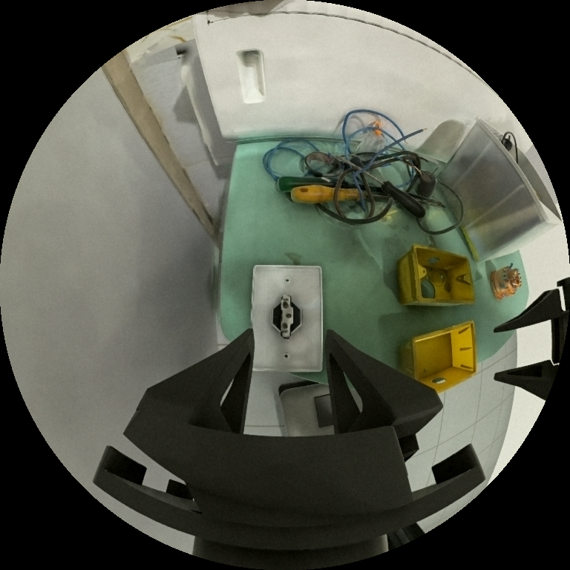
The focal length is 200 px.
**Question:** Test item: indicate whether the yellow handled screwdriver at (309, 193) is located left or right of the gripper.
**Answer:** right

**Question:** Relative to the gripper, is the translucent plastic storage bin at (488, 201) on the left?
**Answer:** no

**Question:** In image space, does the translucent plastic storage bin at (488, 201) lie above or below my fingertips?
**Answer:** above

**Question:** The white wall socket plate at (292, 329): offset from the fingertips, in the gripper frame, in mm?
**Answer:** right by 4 millimeters / down by 47 millimeters / forward by 65 millimeters

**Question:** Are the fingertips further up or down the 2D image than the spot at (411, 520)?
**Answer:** up

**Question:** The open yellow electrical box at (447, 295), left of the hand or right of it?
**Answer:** right

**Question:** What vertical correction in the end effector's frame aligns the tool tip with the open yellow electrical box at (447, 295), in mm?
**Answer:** down by 28 millimeters

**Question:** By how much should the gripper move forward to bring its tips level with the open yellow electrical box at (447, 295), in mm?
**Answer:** 98 millimeters

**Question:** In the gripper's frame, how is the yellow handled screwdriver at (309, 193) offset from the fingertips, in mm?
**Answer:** right by 25 millimeters / up by 83 millimeters / forward by 165 millimeters

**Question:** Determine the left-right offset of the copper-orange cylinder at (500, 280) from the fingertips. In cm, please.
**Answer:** right by 37.2 centimeters

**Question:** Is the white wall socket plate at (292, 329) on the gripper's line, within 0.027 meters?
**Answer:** no

